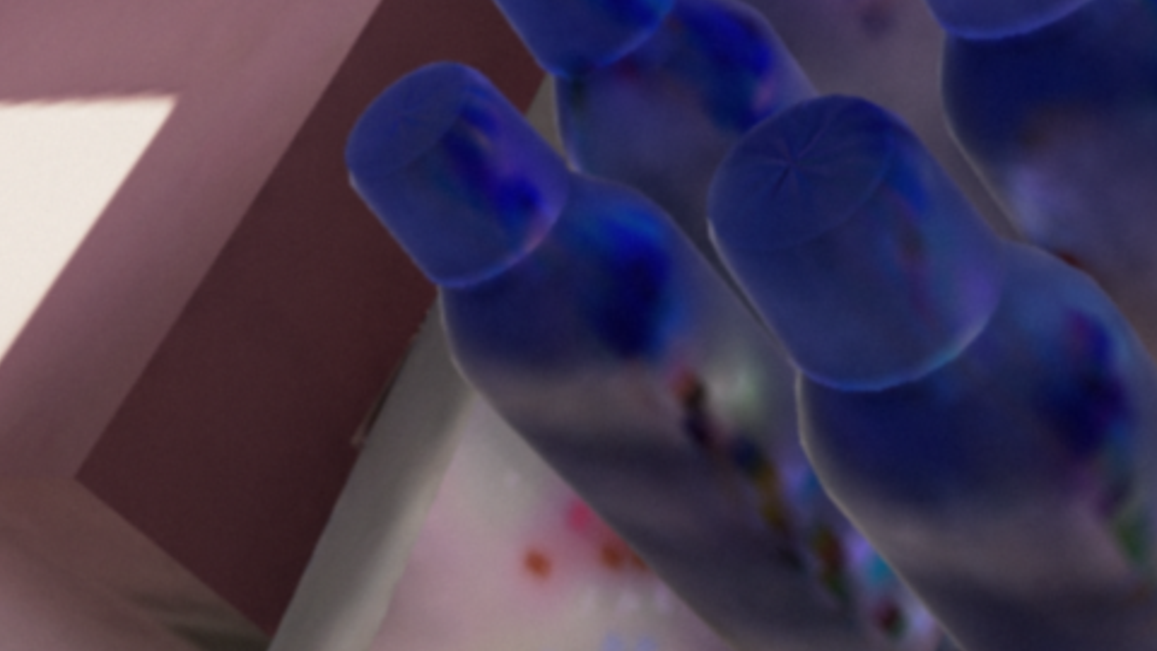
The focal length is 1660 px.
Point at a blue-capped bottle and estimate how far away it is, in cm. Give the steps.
Location: (659, 452)
Endpoints: (556, 474), (737, 297)
Span in pixels = sqrt((737 - 556)**2 + (474 - 297)**2) = 253 px
True span ~ 2.4 cm
Depth = focal length * true span / span in pixels = 1660 * 2.4 / 253 = 15.7 cm
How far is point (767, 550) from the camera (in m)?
0.157
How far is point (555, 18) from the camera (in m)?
0.153
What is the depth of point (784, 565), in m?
0.159
